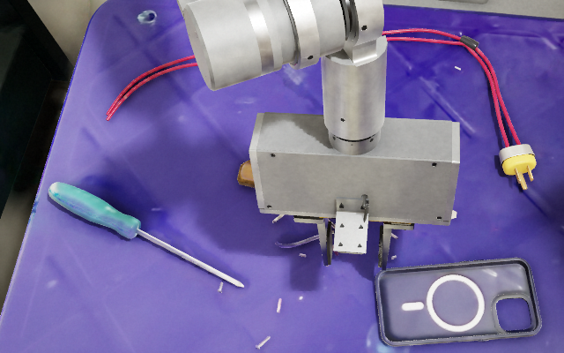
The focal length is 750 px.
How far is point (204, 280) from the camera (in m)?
0.785
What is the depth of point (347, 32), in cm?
48.3
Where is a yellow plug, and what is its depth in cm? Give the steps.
Pixel: (521, 161)
Endpoints: (510, 157), (533, 177)
Apparent size = sqrt((533 - 510)^2 + (177 - 157)^2) = 30 px
True size ≈ 3.0 cm
Depth = focal length * true size / apparent size = 750 * 3.0 / 30 = 75.0 cm
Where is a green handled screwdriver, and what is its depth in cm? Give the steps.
Pixel: (127, 229)
Endpoints: (49, 187), (242, 283)
Apparent size = sqrt((242 - 49)^2 + (283 - 187)^2) = 216 px
True size ≈ 23.8 cm
Depth = focal length * true size / apparent size = 750 * 23.8 / 216 = 82.6 cm
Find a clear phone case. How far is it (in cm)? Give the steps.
Pixel: (404, 304)
Endpoints: (378, 310), (536, 295)
Apparent size = sqrt((536 - 378)^2 + (310 - 295)^2) = 159 px
True size ≈ 15.5 cm
Depth = focal length * true size / apparent size = 750 * 15.5 / 159 = 73.1 cm
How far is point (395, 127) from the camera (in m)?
0.600
